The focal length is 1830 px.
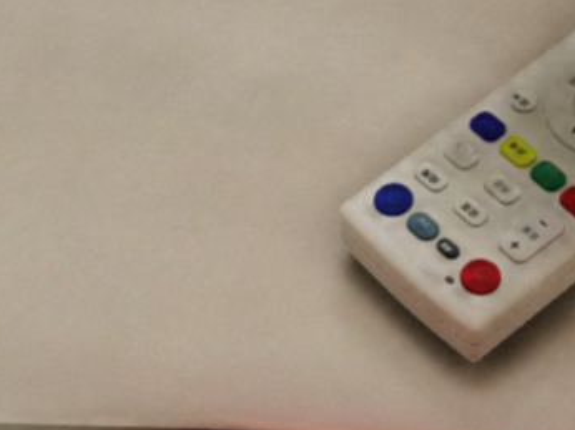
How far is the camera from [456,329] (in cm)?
41.7

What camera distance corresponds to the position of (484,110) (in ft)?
1.466

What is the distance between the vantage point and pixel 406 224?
1.405 feet

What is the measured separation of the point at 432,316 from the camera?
1.387 ft

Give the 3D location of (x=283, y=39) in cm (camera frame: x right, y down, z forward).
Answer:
(-0.1, -4.7, 49.2)

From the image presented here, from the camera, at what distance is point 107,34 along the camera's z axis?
49.7 cm

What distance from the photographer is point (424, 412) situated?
42.1 centimetres

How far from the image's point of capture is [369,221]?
43.0cm

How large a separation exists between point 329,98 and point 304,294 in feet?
0.202

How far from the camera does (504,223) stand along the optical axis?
426mm

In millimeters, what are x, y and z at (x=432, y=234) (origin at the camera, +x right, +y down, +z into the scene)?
(34, 5, 425)

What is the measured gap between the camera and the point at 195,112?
0.479 m

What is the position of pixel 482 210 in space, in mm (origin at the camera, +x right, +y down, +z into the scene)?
(46, -1, 428)
